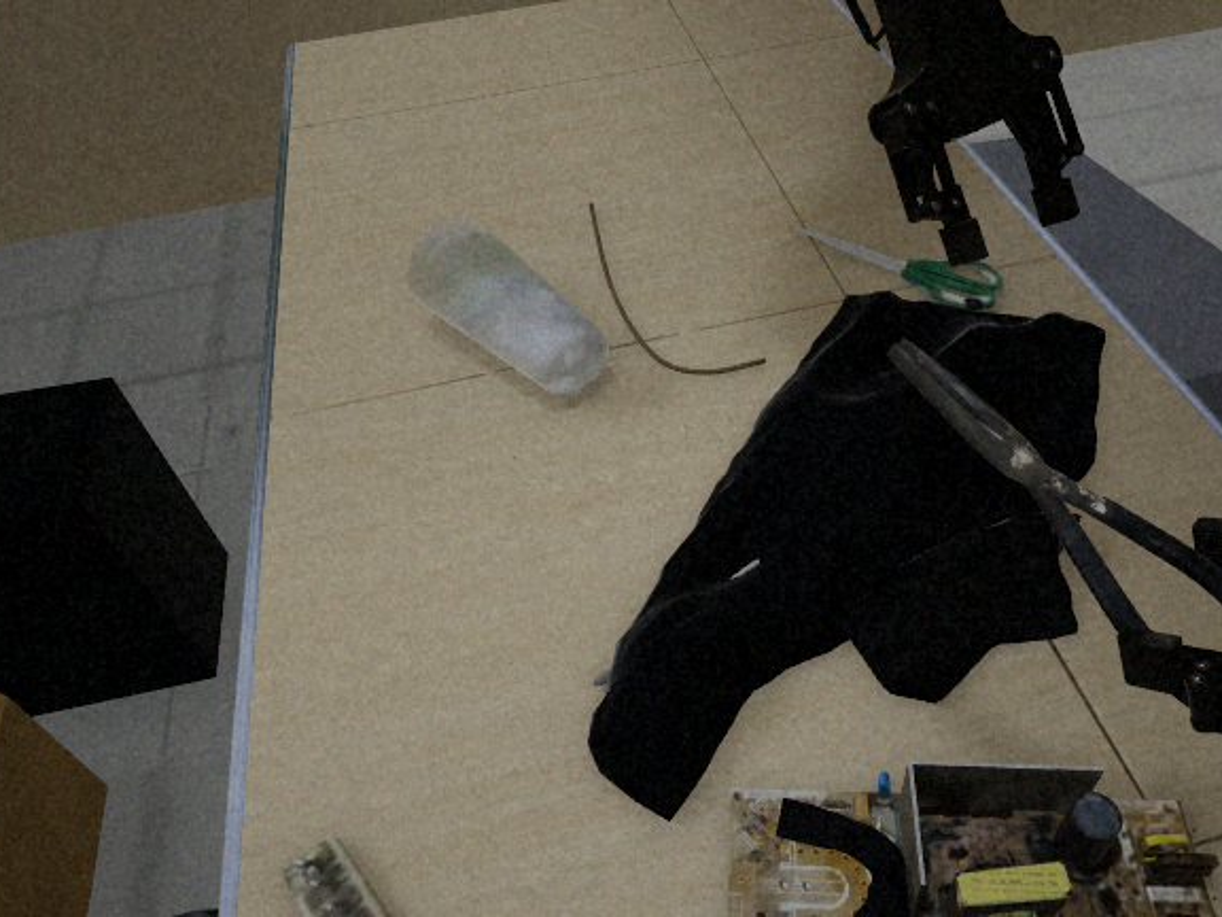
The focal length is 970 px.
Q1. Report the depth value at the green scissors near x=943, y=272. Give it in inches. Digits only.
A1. 28

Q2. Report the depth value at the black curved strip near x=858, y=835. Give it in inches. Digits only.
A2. 17

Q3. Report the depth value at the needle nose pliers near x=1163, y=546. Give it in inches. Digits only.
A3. 14

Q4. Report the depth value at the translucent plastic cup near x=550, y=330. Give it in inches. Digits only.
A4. 25

